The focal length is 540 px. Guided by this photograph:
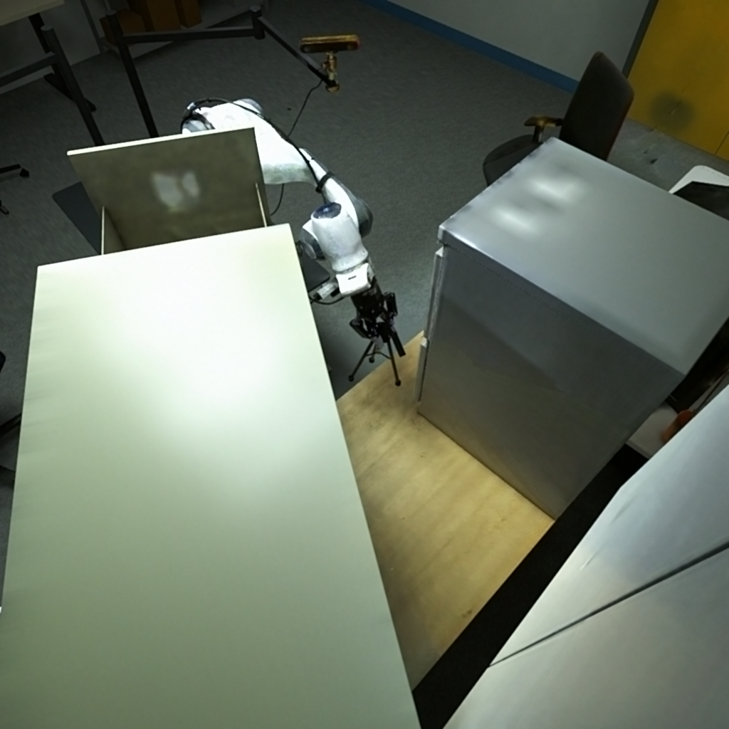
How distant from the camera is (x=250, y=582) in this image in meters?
0.56

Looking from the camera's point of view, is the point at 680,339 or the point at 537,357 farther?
the point at 537,357

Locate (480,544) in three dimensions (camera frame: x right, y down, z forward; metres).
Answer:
(0.287, 0.448, 1.342)

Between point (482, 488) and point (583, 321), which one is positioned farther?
point (482, 488)

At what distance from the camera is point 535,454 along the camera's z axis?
4.080 ft

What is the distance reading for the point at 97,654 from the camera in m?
0.52

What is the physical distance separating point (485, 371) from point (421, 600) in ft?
1.85

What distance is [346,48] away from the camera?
5.127 ft

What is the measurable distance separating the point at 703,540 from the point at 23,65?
2.06 metres

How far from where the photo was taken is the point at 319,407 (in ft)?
2.21

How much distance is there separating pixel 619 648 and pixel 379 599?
0.29 metres

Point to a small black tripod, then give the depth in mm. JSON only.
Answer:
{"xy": [387, 332], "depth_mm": 1305}

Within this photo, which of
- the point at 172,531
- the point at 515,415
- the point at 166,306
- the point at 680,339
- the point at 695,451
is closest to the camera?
the point at 695,451

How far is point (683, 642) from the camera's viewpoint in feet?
0.77

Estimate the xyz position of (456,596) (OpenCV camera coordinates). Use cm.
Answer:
(21.8, 54.7, 127.5)

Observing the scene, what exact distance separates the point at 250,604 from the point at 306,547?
0.08m

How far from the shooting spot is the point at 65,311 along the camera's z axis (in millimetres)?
761

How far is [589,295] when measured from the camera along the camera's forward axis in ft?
2.94
